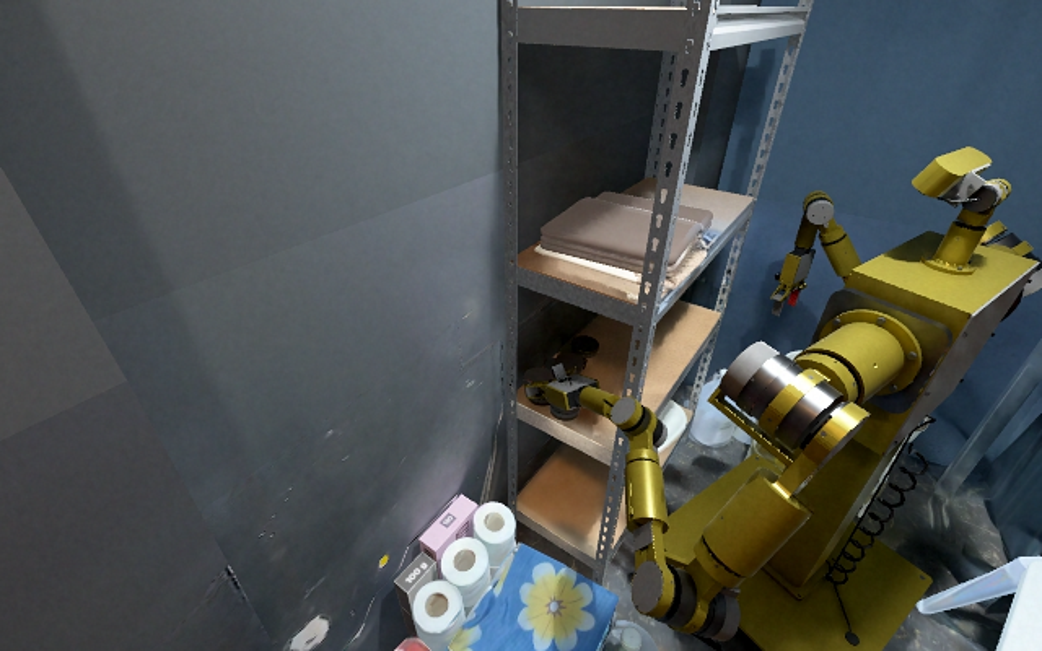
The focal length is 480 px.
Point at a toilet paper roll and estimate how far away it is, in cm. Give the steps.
Pixel: (438, 627)
Opposite edges: (413, 597), (459, 629)
Apparent size = √((459 − 413)² + (629 − 597)²) = 56 px
Real size ≈ 11.4 cm
Distance = focal length × real size / apparent size = 480 × 11.4 / 56 = 97.7 cm
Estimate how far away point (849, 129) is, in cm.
147.9
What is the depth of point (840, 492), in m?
0.99
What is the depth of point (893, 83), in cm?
136.8
